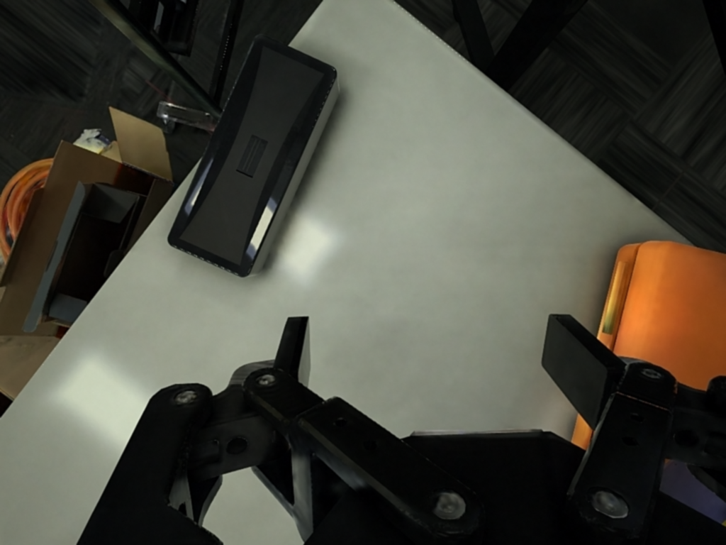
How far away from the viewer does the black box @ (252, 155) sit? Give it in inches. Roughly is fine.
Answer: Close to 9 in.
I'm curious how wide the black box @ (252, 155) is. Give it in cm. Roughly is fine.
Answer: Around 5 cm across.
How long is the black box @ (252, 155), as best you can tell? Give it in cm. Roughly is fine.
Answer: About 12 cm.
